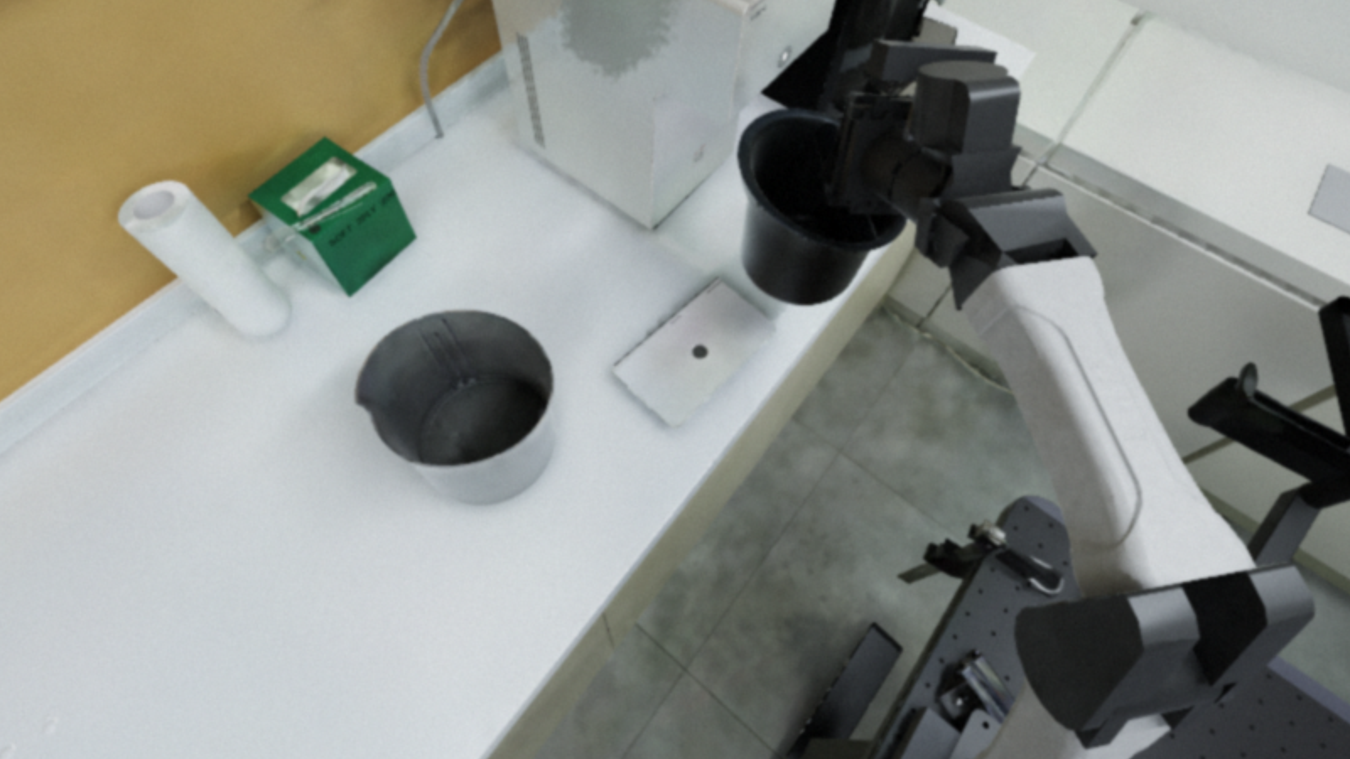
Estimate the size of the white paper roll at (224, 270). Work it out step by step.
True size: about 21.8 cm
Edge pixels: (137, 192), (284, 325)
Apparent size = sqrt((284 - 137)^2 + (325 - 192)^2) = 198 px
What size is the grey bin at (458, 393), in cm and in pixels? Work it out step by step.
True size: about 20.7 cm
Edge pixels: (396, 328), (542, 473)
Apparent size = sqrt((542 - 396)^2 + (473 - 328)^2) = 206 px
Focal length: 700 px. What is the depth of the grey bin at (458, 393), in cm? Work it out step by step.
Depth = focal length * true size / apparent size = 700 * 20.7 / 206 = 70.3 cm
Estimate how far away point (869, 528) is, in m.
1.551
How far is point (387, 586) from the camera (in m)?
0.681
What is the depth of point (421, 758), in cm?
60.8
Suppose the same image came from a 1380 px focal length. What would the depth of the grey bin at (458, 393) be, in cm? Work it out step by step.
Depth = focal length * true size / apparent size = 1380 * 20.7 / 206 = 138.7 cm
